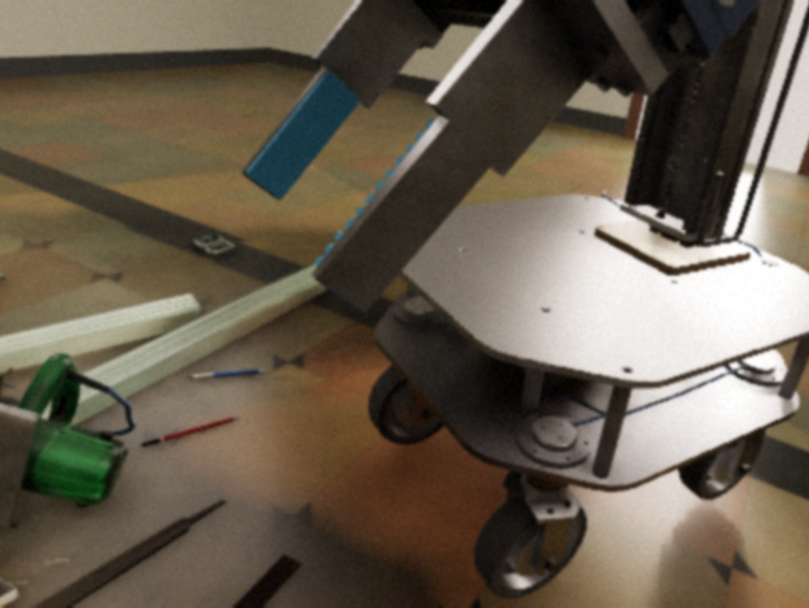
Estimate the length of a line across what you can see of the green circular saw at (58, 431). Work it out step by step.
Actual size: about 20.7 cm
Endpoints: (58, 353), (58, 497)
Apparent size = 497 - 353 = 144 px
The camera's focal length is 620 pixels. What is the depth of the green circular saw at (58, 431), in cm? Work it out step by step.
Distance = focal length * actual size / apparent size = 620 * 20.7 / 144 = 89.1 cm
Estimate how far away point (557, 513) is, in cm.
75.6
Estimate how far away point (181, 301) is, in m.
1.399
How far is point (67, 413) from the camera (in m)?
1.006
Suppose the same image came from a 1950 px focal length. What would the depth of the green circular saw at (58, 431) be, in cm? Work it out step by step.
Distance = focal length * actual size / apparent size = 1950 * 20.7 / 144 = 280.3 cm
